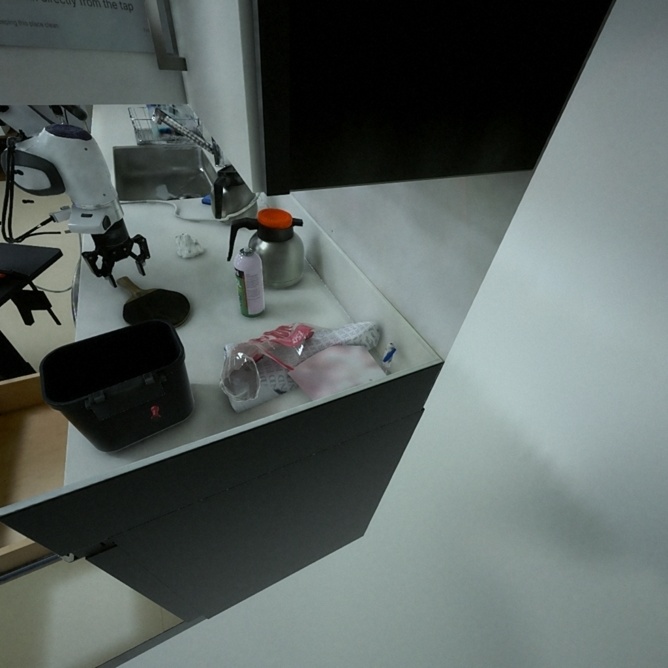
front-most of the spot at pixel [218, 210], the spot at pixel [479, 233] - The spot at pixel [479, 233]
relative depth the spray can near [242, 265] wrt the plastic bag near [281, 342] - 9.9 centimeters
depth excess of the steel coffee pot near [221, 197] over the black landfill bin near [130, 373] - 47.7 centimeters
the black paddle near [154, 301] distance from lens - 85.2 centimeters
